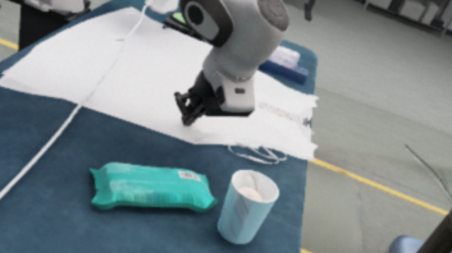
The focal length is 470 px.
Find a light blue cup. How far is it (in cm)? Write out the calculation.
Location: (232, 222)
Edges: (228, 240), (261, 174)
Apparent size = √((261 − 228)² + (240 − 174)²) = 74 px
True size ≈ 12.0 cm
Depth = focal length × true size / apparent size = 470 × 12.0 / 74 = 76.2 cm
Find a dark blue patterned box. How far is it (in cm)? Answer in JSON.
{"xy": [281, 70], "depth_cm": 139.2}
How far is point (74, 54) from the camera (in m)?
1.11
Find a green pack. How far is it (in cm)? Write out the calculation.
Location: (118, 191)
Edges: (96, 185), (208, 188)
Apparent size = √((208 − 96)² + (188 − 185)²) = 112 px
True size ≈ 18.7 cm
Depth = focal length × true size / apparent size = 470 × 18.7 / 112 = 78.5 cm
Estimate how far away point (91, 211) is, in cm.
71.7
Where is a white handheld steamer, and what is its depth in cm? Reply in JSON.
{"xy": [167, 0], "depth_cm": 131.1}
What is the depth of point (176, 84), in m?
1.15
